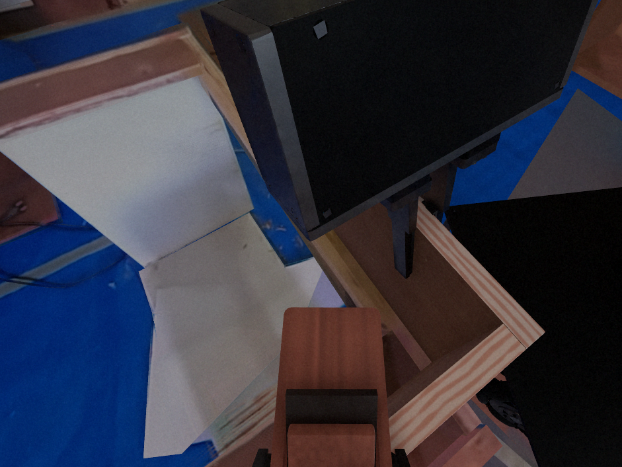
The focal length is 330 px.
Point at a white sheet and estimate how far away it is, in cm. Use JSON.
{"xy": [195, 317], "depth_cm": 86.8}
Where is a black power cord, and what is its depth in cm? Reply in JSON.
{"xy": [99, 272], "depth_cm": 95.2}
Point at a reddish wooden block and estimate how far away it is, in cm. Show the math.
Position in the image: (312, 403)
Edge pixels: (275, 417), (388, 417)
Apparent span = 388 - 275 = 113 px
Actual span ~ 4.0 cm
Depth = focal length * actual span / apparent span = 330 * 4.0 / 113 = 11.7 cm
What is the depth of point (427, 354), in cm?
29.2
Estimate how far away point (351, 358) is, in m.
0.13
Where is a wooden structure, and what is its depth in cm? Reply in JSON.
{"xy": [138, 155], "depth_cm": 70.1}
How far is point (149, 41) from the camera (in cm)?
56.0
